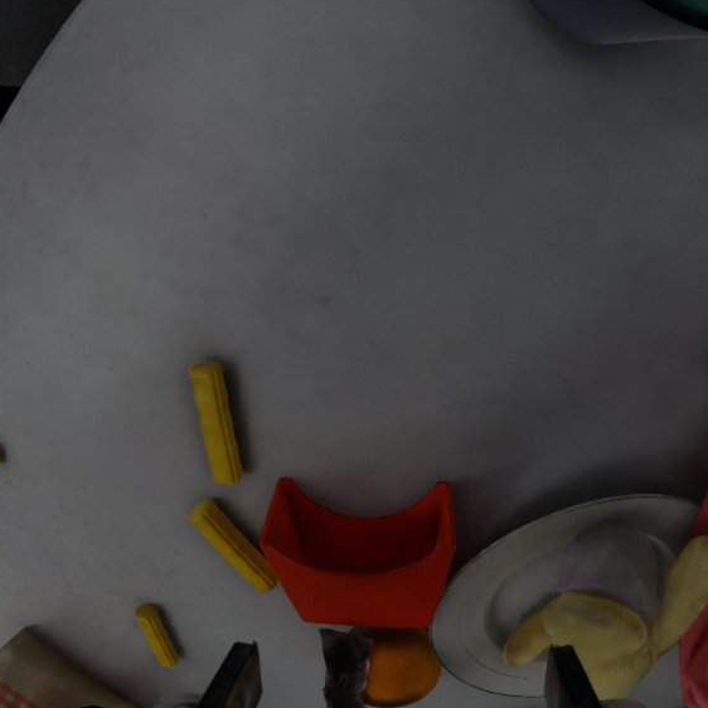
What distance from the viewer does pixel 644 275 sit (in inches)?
6.54

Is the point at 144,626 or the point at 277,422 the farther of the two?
the point at 144,626

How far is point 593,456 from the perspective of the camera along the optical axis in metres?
0.197

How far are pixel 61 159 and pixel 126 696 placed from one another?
1.282 ft

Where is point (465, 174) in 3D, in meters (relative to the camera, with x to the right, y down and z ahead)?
(0.037, -0.060, 0.161)

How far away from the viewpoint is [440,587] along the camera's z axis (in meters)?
0.191

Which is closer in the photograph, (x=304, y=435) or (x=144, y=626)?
(x=304, y=435)

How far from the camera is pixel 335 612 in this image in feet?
0.690

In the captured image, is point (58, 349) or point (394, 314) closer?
point (394, 314)

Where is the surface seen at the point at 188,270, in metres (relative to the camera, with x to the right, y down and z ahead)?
(-0.063, -0.030, 0.186)

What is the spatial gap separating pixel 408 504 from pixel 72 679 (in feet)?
1.066

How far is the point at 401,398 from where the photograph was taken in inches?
7.68

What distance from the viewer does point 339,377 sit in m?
0.195

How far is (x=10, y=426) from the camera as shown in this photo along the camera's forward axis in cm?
23.0

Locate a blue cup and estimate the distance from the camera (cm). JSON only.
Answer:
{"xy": [592, 15], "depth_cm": 9.8}

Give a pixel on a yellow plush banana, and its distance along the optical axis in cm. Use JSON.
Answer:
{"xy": [620, 619], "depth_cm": 15.6}

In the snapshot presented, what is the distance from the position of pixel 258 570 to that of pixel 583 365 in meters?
0.169

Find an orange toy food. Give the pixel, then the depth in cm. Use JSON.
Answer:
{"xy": [408, 656], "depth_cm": 21.3}

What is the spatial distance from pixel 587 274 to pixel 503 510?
0.108 meters

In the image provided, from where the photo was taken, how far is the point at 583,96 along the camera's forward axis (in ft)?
0.477
